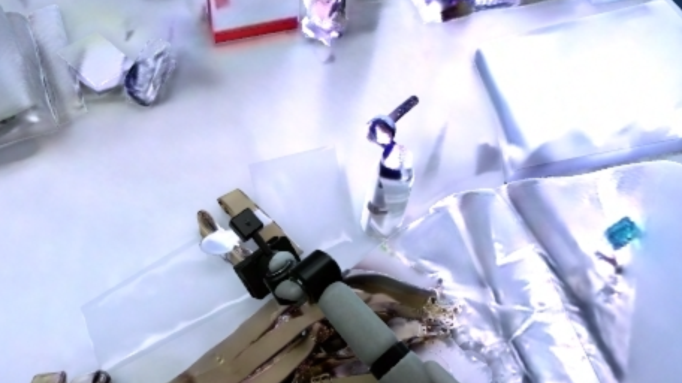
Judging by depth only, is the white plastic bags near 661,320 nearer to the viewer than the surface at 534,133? yes
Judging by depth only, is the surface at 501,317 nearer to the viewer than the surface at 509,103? yes
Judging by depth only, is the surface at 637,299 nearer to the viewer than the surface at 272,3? yes
